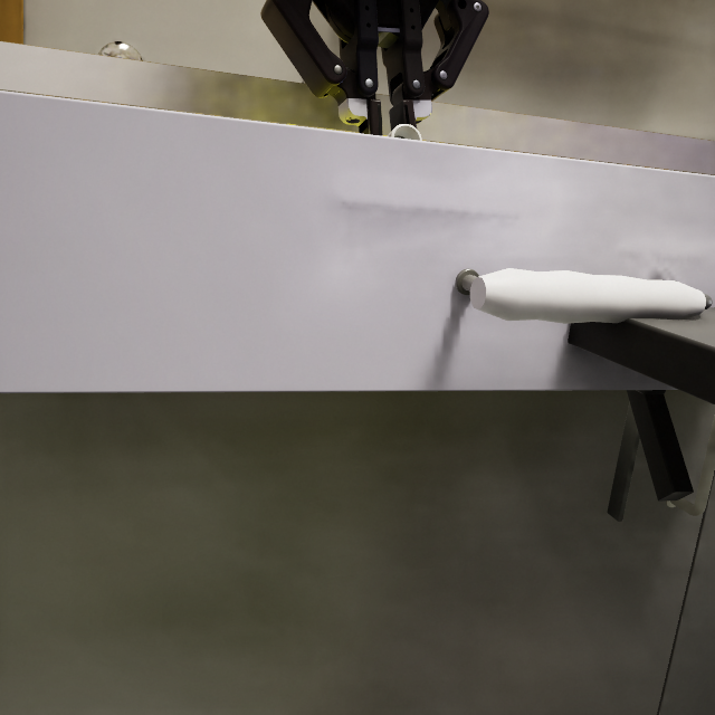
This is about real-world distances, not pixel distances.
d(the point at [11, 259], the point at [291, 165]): 13.1 cm
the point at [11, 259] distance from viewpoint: 33.9 cm
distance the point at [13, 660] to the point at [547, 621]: 45.2 cm
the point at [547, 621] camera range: 72.2 cm
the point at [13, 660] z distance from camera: 55.7 cm
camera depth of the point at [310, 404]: 58.2 cm
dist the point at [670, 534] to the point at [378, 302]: 48.9 cm
